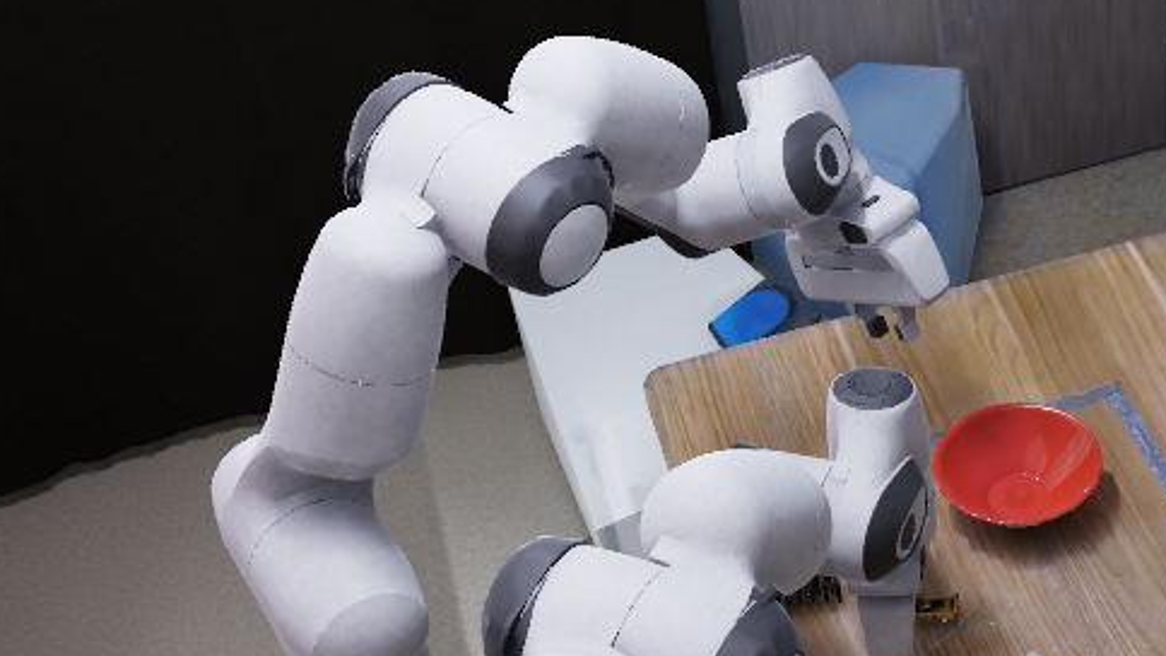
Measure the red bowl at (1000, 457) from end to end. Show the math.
Real span: about 16.4 cm
Endpoints: (932, 464), (1102, 464)
Span in the image = 1102 - 932 = 170 px
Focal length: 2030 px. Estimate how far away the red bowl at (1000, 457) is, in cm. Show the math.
Depth = focal length * real span / span in the image = 2030 * 16.4 / 170 = 195.8 cm
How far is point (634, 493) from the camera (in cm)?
286.2
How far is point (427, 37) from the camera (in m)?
3.07
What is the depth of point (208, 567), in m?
3.24
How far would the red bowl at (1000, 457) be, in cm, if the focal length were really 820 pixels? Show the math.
Depth = focal length * real span / span in the image = 820 * 16.4 / 170 = 79.1 cm
